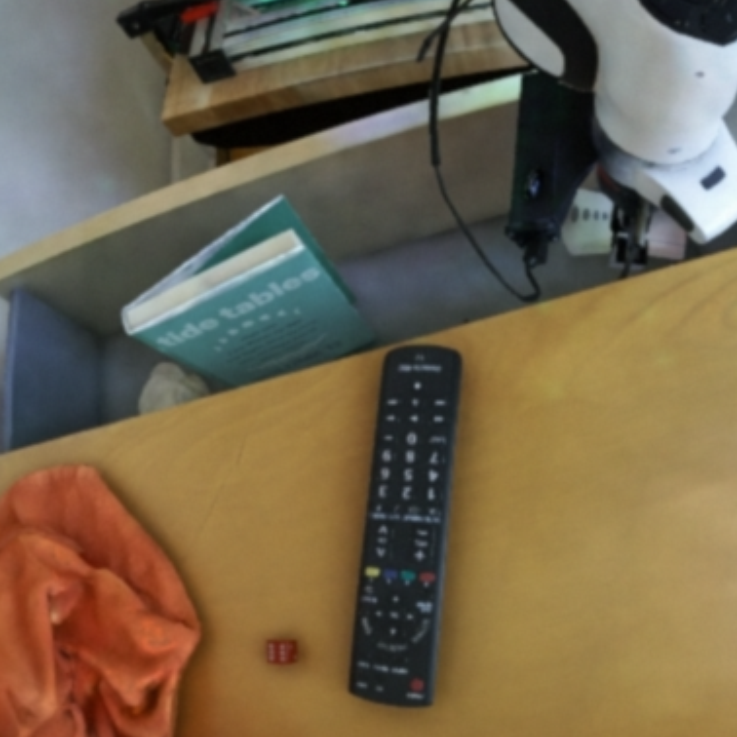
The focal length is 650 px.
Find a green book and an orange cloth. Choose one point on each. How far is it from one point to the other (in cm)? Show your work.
Green book: pixel (273, 279), depth ≈ 47.9 cm
Orange cloth: pixel (57, 552), depth ≈ 34.9 cm
Gap across the image ≈ 21.8 cm
Depth gap = 47.9 - 34.9 = 13.0 cm
Total distance = √(gap across the image² + depth gap²) = √(21.8² + 13.0²) = 25.4 cm
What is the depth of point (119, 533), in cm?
38.2
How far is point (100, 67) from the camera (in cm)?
106.2
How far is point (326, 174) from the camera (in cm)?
58.2
